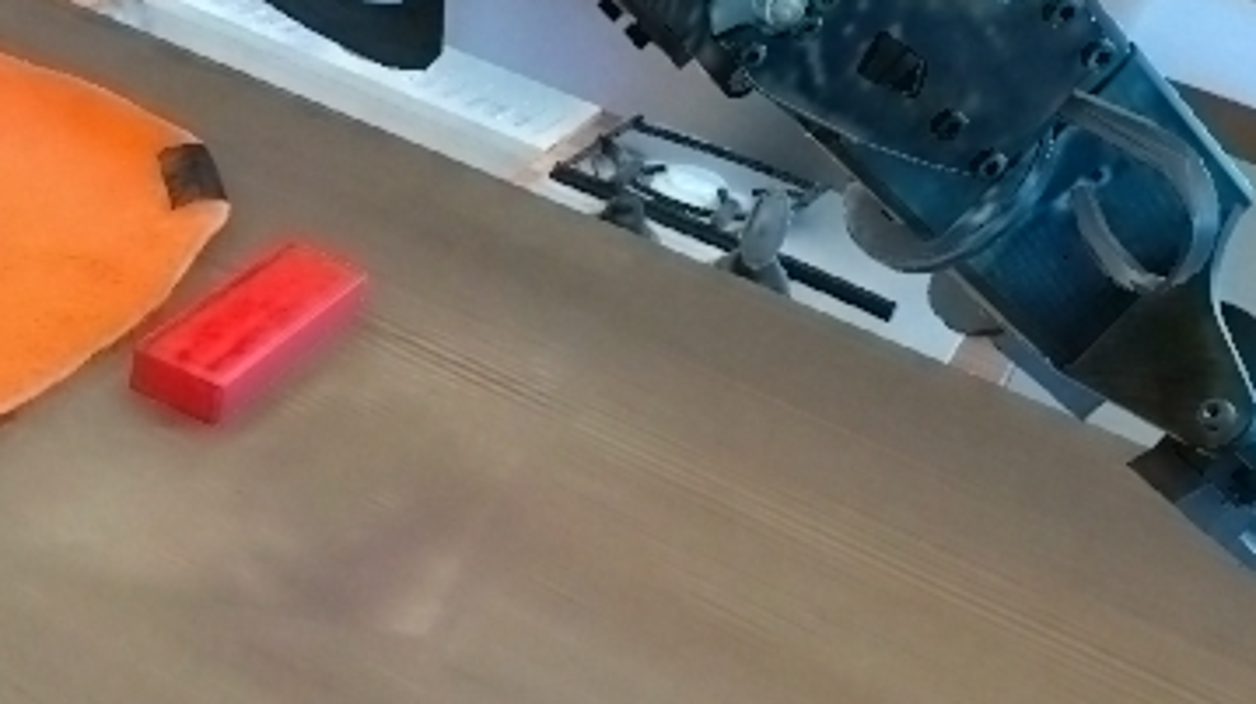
What's the red block at 299,288's width?
3.2 cm
What is the distance between the camera and the red block at 299,288?
48.7 cm
